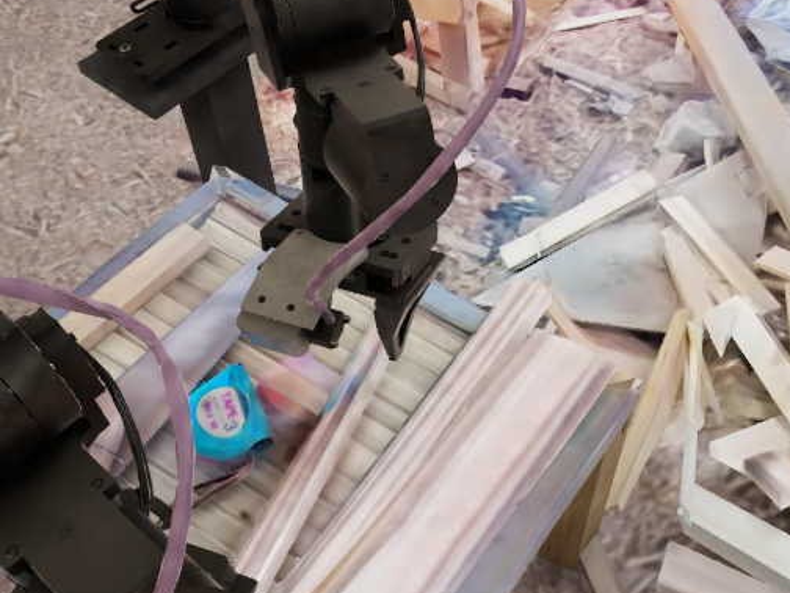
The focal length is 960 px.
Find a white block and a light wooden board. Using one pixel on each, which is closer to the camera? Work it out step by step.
White block: pixel (518, 259), depth ≈ 123.7 cm
Light wooden board: pixel (162, 264), depth ≈ 75.5 cm
Depths: 75.5 < 123.7
Answer: light wooden board
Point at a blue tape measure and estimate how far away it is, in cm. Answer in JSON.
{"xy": [228, 396], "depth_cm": 66.4}
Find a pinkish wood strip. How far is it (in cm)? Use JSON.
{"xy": [300, 493], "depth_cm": 65.5}
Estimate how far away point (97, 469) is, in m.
0.388
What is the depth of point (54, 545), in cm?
36.6
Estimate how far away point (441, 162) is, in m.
0.447
